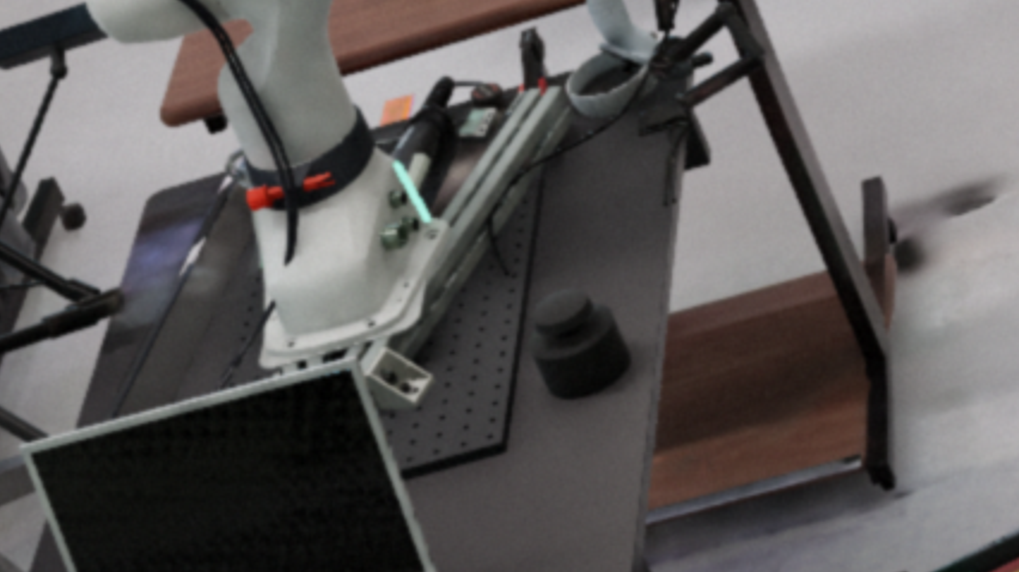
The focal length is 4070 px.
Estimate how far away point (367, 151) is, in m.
3.740
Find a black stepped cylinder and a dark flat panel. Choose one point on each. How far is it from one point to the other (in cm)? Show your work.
Black stepped cylinder: at (587, 331), depth ≈ 356.2 cm
Dark flat panel: at (156, 357), depth ≈ 388.0 cm
Offset across the image ≈ 41.2 cm
Depth offset = 388.0 − 356.2 = 31.8 cm
Total distance = √(offset across the image² + depth offset²) = √(41.2² + 31.8²) = 52.0 cm
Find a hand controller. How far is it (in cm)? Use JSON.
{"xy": [637, 53], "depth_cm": 398.5}
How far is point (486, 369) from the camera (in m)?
3.646
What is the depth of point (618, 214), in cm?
381.6
